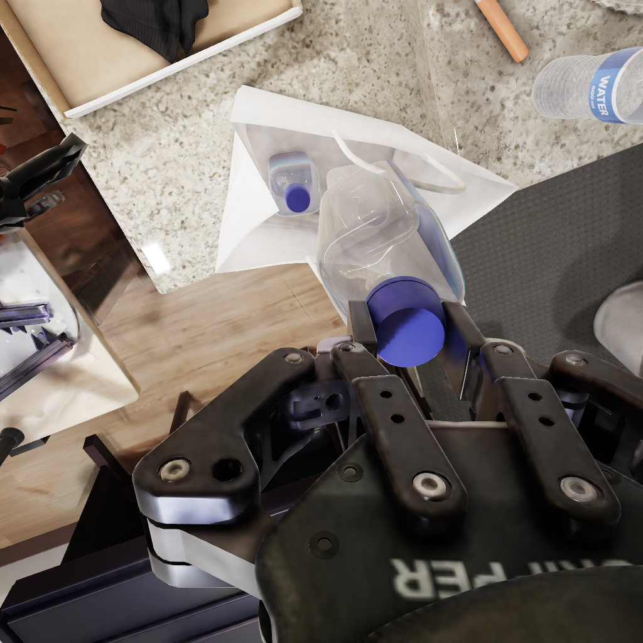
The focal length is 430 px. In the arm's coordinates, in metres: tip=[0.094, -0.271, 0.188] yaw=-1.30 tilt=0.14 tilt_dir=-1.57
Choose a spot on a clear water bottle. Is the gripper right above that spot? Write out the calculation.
Clear water bottle: pixel (620, 71)
Going straight down, the gripper lands at: (335, 218)
Offset right in the picture ≈ 0.271 m
Offset up in the picture ≈ 0.104 m
Picture right, in the arm's axes = (cos(yaw), sin(yaw)) = (cos(-1.30), sin(-1.30)) = (0.267, -0.964)
Picture up, in the arm's axes = (-sin(yaw), cos(yaw)) = (0.964, 0.267)
Move = offset right × picture right + offset up × picture up = 0.271 × (0.267, -0.964) + 0.104 × (0.964, 0.267) = (0.173, -0.233) m
New position = tip + move = (0.094, -0.271) + (0.173, -0.233) = (0.267, -0.504) m
Length of the move = √(0.173² + (-0.233)²) = 0.290 m
Lined up (within 0.02 m)? 0.290 ≥ 0.02, so no
